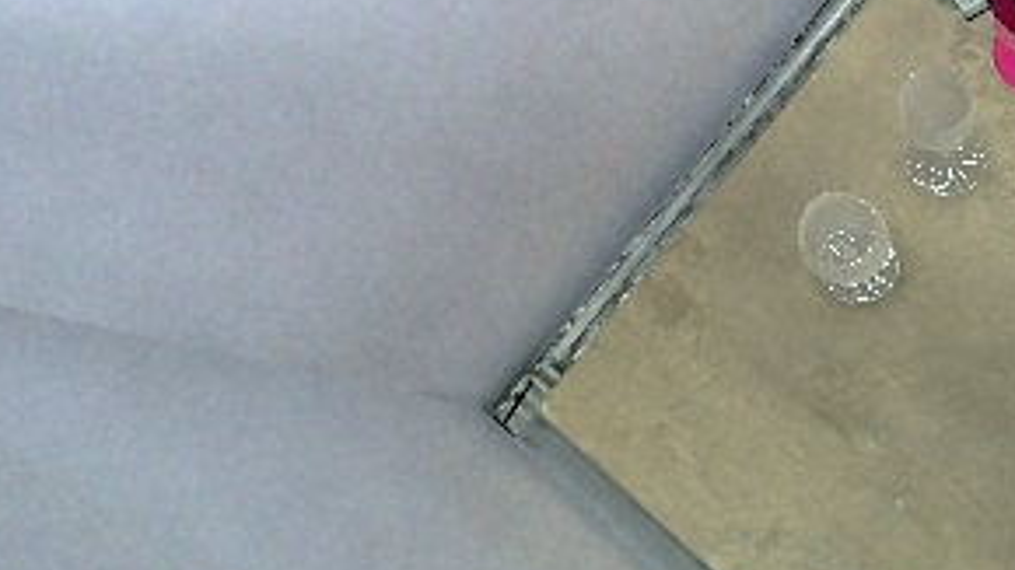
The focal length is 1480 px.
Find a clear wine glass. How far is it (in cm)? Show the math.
Pixel: (852, 267)
Edge pixels: (819, 277), (881, 215)
Span in the image = √((881 - 819)² + (277 - 215)²) = 88 px
True span ≈ 6.7 cm
Depth = focal length · true span / span in the image = 1480 · 6.7 / 88 = 112.7 cm
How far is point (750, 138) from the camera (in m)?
1.36
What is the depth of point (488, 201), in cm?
109.4
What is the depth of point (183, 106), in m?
0.73
